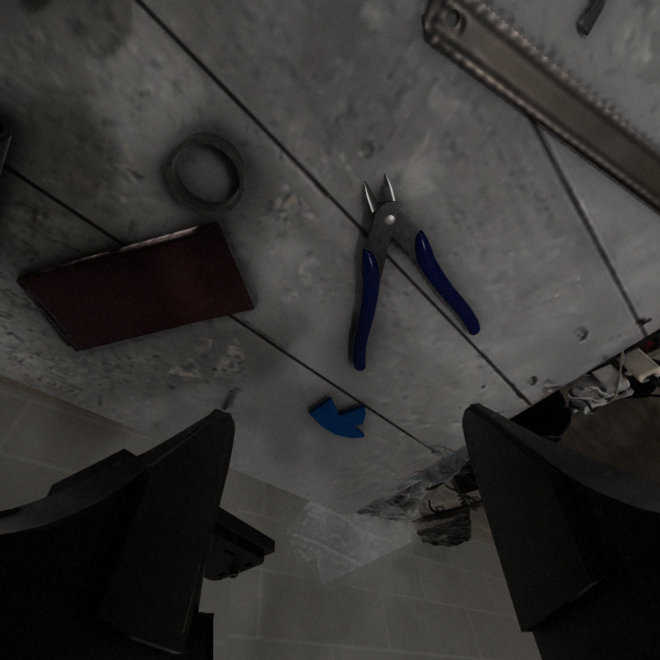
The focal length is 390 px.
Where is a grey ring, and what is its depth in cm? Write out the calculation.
Position in the image: (235, 155)
Edge pixels: (179, 201), (234, 146)
Apparent span = sqrt((234 - 179)**2 + (201 - 146)**2) = 78 px
Real span ~ 3.5 cm
Depth = focal length * real span / apparent span = 390 * 3.5 / 78 = 17.5 cm
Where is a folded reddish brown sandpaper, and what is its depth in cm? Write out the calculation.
Position in the image: (185, 271)
Edge pixels: (45, 318), (236, 264)
Apparent span = sqrt((236 - 45)**2 + (318 - 264)**2) = 198 px
Real span ~ 10.7 cm
Depth = focal length * real span / apparent span = 390 * 10.7 / 198 = 21.1 cm
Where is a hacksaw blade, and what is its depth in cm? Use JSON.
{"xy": [522, 66], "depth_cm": 17.1}
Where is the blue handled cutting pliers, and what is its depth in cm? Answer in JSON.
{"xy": [380, 227], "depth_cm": 20.1}
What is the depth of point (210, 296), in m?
0.217
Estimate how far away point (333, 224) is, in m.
0.207
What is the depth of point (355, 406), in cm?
29.6
